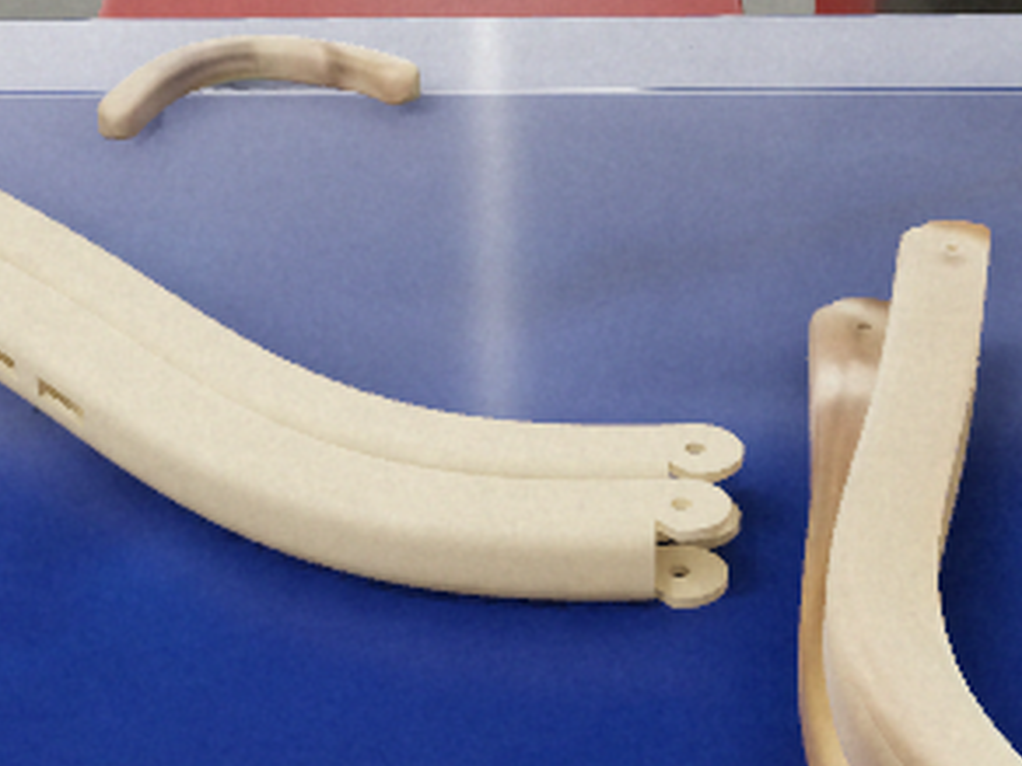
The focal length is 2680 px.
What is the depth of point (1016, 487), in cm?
30.0
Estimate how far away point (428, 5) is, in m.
1.222
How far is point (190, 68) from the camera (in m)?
0.398
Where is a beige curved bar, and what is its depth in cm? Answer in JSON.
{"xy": [1, 222], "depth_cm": 34.3}
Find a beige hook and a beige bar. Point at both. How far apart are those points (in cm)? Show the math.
Beige hook: at (208, 68), depth ≈ 40.0 cm
Beige bar: at (901, 683), depth ≈ 23.7 cm
Offset in the image plane ≈ 10.8 cm
Depth offset = 40.0 - 23.7 = 16.3 cm
Total distance = sqrt(offset in the image plane^2 + depth offset^2) = sqrt(10.8^2 + 16.3^2) = 19.6 cm
